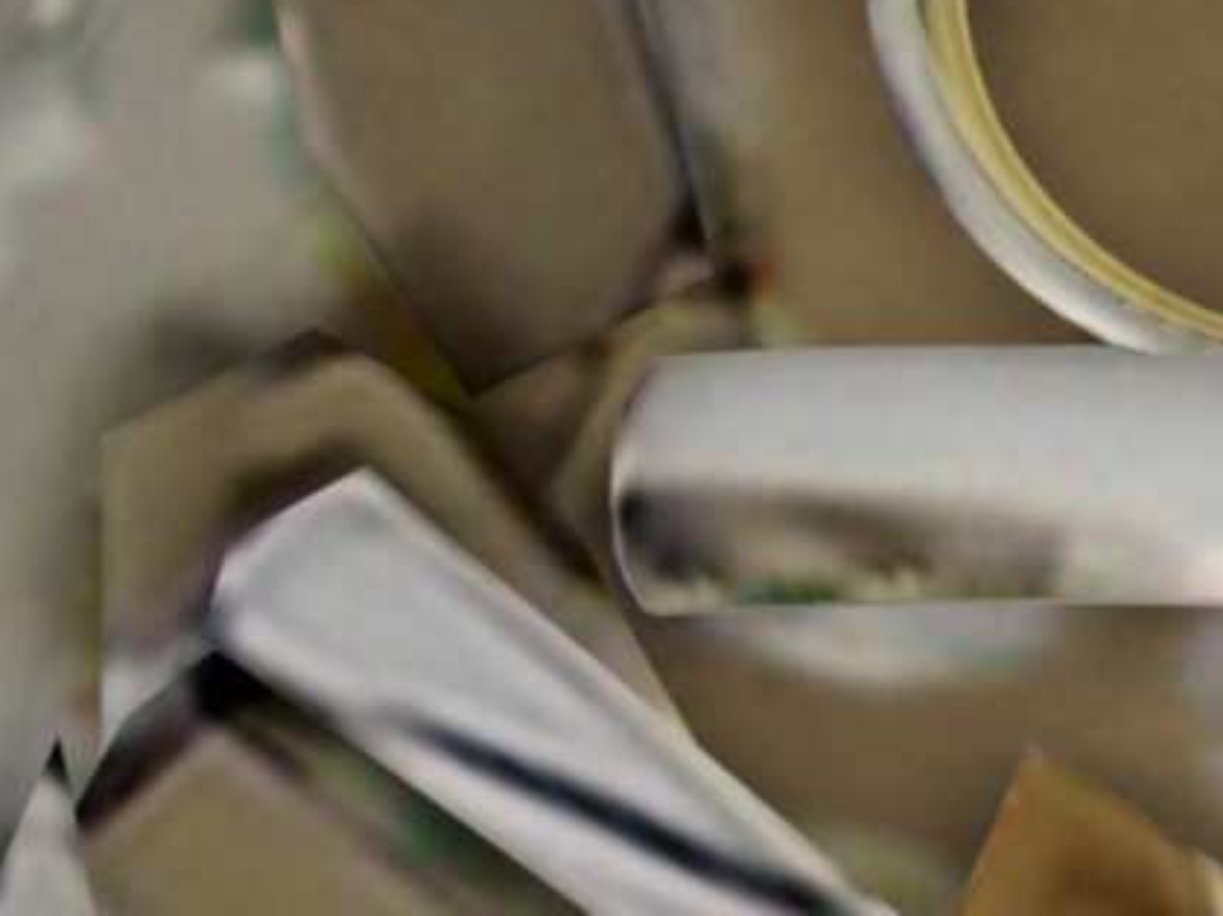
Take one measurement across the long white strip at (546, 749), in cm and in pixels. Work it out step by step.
Physical span ~ 2.0 cm
Edges: (477, 831), (610, 674)
Span in pixels = sqrt((610 - 477)**2 + (831 - 674)**2) = 206 px
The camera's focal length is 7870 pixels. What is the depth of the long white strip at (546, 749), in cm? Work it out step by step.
Distance = focal length * physical span / span in pixels = 7870 * 2.0 / 206 = 76.4 cm
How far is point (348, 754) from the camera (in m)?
0.773
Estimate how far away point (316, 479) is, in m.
0.784
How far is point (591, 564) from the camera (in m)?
0.783
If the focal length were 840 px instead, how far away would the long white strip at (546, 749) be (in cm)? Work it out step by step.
Distance = focal length * physical span / span in pixels = 840 * 2.0 / 206 = 8.2 cm
